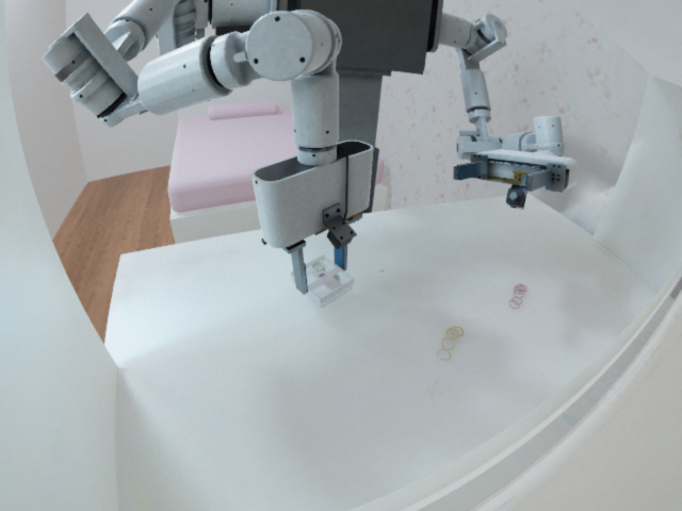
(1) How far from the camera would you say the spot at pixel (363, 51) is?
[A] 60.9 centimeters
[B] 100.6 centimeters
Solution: A
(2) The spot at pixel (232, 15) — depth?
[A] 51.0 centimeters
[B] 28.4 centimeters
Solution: A
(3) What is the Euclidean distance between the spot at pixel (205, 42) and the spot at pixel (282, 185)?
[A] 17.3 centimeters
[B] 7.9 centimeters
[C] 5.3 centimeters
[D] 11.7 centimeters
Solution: A
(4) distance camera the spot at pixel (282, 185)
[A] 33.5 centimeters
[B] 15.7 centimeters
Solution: A
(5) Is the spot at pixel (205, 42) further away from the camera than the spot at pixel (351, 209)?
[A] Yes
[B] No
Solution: B
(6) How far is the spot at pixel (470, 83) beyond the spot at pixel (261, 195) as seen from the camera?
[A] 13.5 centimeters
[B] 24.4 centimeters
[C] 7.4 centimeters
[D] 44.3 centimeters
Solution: D
